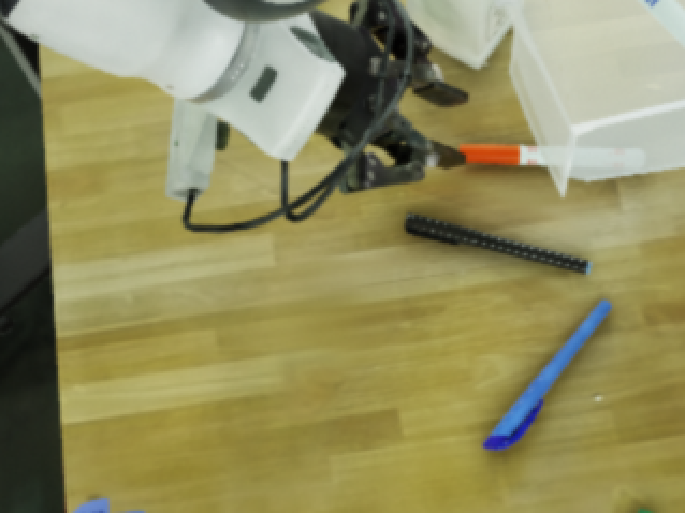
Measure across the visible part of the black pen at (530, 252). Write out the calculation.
Actual size ≈ 8.5 cm
Edges: (474, 238), (590, 267)
Size in the image = √((590 - 474)² + (267 - 238)²) = 120 px
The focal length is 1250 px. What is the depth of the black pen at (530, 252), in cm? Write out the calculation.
Depth = focal length × actual size / size in the image = 1250 × 8.5 / 120 = 88.5 cm
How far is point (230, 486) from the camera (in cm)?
85.9
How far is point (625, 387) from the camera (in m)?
0.87
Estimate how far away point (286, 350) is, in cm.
89.3
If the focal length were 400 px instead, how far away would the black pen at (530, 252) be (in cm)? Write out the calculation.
Depth = focal length × actual size / size in the image = 400 × 8.5 / 120 = 28.3 cm
